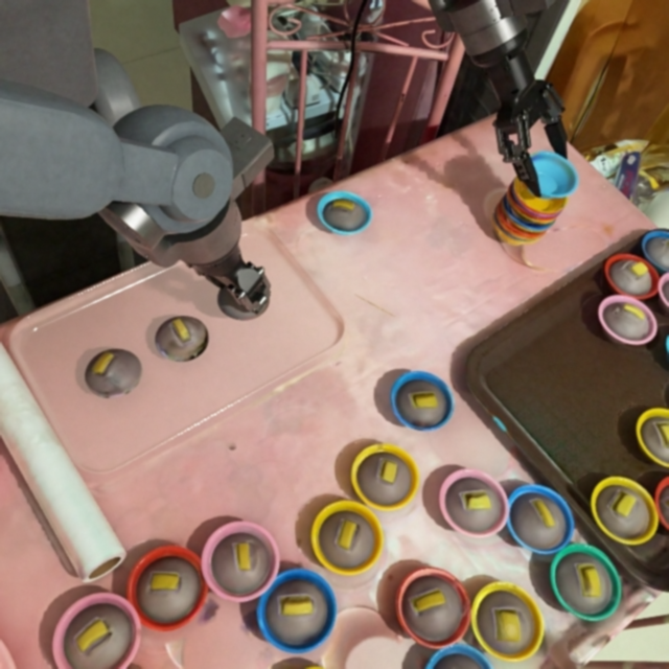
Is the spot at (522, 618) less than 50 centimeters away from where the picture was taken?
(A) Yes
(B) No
(B) No
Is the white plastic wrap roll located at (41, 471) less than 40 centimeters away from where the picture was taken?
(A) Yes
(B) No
(B) No
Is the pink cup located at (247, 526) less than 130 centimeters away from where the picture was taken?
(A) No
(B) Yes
(B) Yes
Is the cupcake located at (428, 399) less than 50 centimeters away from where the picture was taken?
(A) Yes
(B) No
(B) No
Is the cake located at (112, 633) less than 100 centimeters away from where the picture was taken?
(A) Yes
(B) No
(A) Yes
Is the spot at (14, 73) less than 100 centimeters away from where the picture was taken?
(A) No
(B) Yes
(B) Yes
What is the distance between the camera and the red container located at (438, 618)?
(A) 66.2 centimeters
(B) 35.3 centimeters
(A) 66.2 centimeters
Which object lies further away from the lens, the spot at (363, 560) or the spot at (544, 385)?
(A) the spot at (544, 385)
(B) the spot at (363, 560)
(A) the spot at (544, 385)
